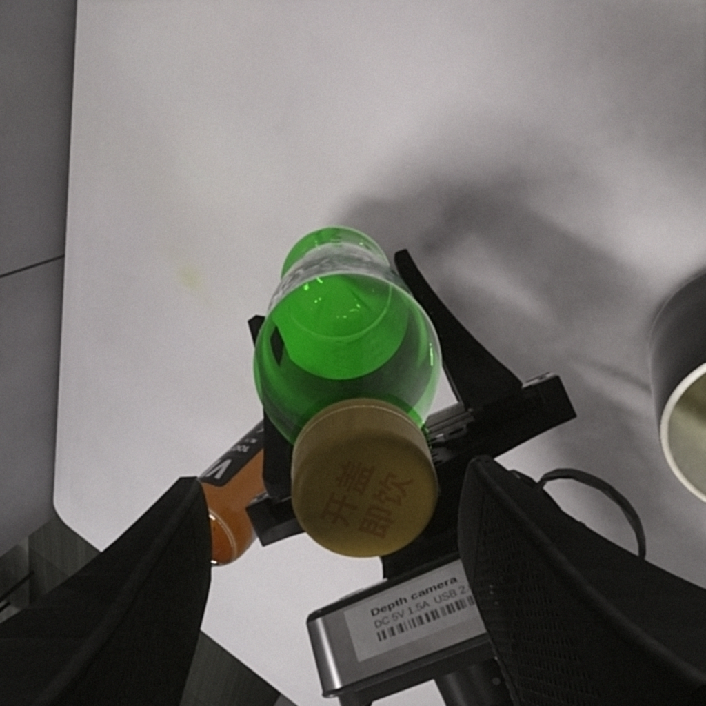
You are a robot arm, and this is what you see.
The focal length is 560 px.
The approach depth from the fingertips to the spot at column 449, row 159 is about 22.9 cm.
The spot at column 449, row 159 lies to the gripper's right.
The fingertips would come level with the spot at column 438, row 526 after a forward move of 8.3 cm.
Pointing the fingers straight at the spot at column 438, row 526 calls for a shift of 4.3 cm to the right and 6.7 cm down.
Along the gripper's own axes, the spot at column 196, row 209 is offset from the fingertips by 8.8 cm to the left, 3.3 cm up and 32.8 cm forward.
